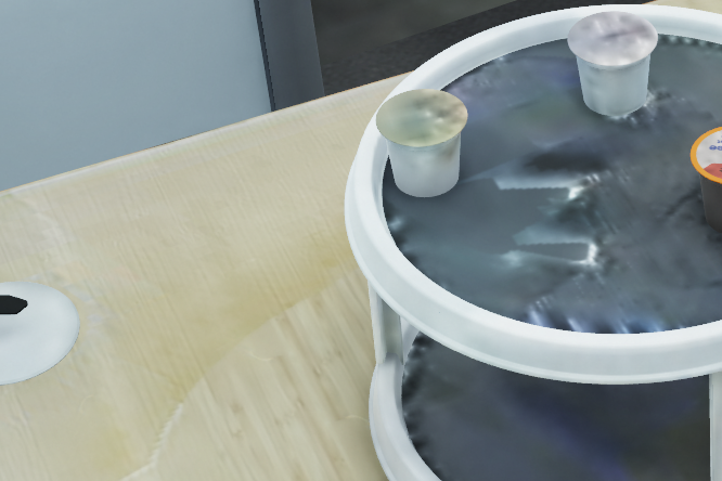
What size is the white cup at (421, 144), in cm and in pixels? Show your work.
Real size ≈ 6.1 cm
Endpoints: (421, 88), (421, 196)
Size in the image = 196 − 88 = 108 px
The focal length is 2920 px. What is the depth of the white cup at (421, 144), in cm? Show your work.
Distance = focal length × real size ÷ size in the image = 2920 × 6.1 ÷ 108 = 164.9 cm
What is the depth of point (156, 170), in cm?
195.1
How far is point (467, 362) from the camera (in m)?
1.746
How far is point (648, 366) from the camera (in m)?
1.508
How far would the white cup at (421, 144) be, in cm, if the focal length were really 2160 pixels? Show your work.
Distance = focal length × real size ÷ size in the image = 2160 × 6.1 ÷ 108 = 122.0 cm
